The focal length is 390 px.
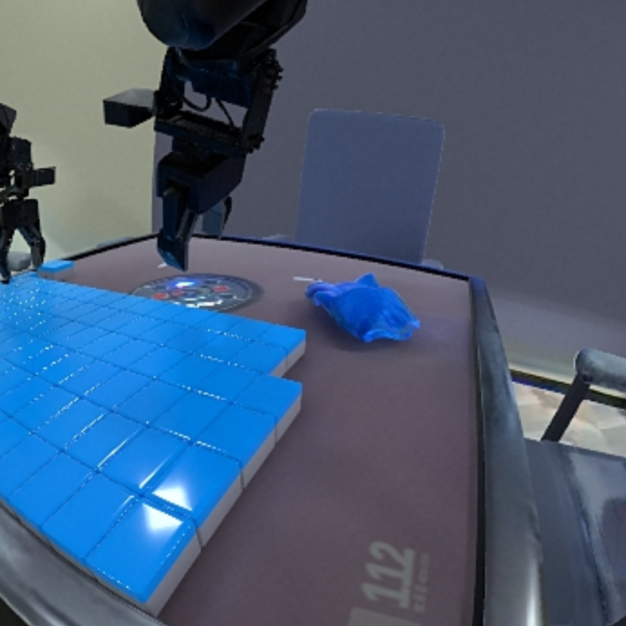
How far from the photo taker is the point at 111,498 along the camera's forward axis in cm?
17.4

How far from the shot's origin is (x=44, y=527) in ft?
0.481

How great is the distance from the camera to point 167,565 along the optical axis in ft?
0.477

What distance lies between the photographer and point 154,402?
26.4 centimetres

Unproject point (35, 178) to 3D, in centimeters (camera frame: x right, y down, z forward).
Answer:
(-43.5, -22.3, 47.6)

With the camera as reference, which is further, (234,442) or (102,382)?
(102,382)

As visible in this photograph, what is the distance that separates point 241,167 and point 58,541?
1.186 feet

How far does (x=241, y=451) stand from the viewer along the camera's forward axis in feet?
0.731

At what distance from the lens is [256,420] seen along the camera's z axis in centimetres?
25.4

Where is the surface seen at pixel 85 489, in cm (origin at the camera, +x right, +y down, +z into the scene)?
(-13.2, 9.2, 17.7)

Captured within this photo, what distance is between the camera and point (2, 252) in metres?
0.533

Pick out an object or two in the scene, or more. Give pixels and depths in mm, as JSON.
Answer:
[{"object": "blue tile", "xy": [208, 476], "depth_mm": 200}, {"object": "blue cloth", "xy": [389, 310], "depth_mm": 449}]

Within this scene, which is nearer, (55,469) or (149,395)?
(55,469)

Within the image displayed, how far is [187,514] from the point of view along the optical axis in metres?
0.172

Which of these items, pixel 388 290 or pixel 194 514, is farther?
pixel 388 290

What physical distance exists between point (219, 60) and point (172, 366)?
24.8 centimetres

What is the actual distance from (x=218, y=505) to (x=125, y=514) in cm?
5.3

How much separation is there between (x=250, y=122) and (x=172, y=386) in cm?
22.4
